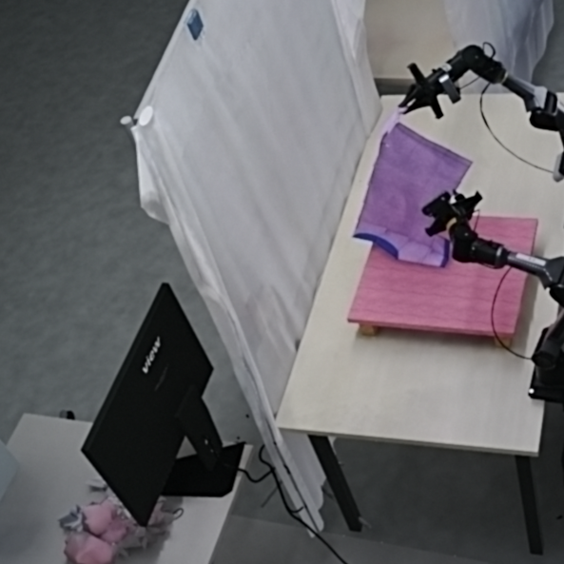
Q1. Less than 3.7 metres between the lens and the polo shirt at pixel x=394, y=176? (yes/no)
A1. Yes.

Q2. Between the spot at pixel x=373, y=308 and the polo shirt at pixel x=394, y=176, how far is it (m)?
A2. 0.38

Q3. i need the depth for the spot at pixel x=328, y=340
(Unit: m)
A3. 2.88

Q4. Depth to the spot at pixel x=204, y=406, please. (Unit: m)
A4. 2.60

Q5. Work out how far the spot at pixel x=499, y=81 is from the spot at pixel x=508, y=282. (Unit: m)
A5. 0.55

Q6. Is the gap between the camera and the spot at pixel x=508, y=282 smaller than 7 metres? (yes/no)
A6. Yes.

